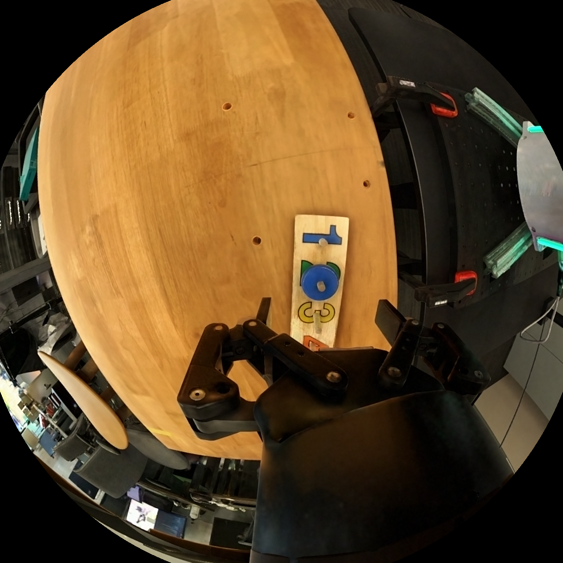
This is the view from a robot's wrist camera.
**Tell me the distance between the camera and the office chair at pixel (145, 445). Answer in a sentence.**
Looking through the camera, the office chair at pixel (145, 445) is about 88 cm away.

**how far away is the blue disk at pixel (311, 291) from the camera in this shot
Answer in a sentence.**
The estimated depth of the blue disk at pixel (311, 291) from the camera is 21 cm.

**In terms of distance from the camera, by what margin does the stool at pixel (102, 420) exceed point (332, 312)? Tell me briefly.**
Depth-wise, the stool at pixel (102, 420) exceeds point (332, 312) by 15 cm.

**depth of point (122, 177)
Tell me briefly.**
The distance from the camera to point (122, 177) is 19 cm.

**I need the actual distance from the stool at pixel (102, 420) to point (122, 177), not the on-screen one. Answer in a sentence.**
Measured in 3D, the distance from the stool at pixel (102, 420) to point (122, 177) is 71 cm.

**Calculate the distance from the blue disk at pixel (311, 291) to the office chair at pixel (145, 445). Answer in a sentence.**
The distance from the blue disk at pixel (311, 291) to the office chair at pixel (145, 445) is 161 cm.

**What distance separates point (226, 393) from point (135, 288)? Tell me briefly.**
Straight-line distance, point (226, 393) to point (135, 288): 26 cm.

